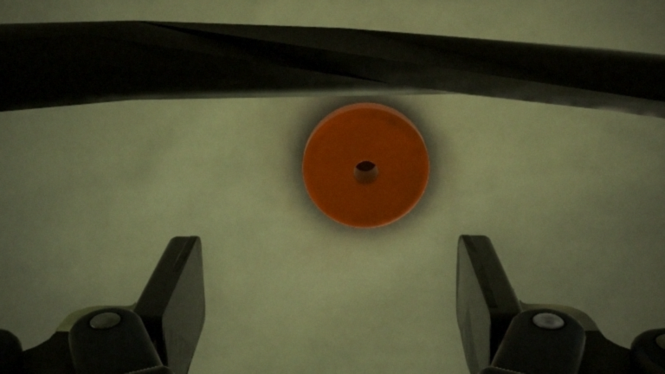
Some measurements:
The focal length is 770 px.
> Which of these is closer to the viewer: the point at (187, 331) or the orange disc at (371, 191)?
The point at (187, 331)
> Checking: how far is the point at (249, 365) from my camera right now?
Approx. 262mm
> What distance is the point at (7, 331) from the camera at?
Approx. 124mm
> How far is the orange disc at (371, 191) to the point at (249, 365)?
Approx. 80mm
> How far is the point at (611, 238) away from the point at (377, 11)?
Approx. 103mm
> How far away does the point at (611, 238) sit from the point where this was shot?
Approx. 243mm
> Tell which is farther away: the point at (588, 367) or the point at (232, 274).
The point at (232, 274)
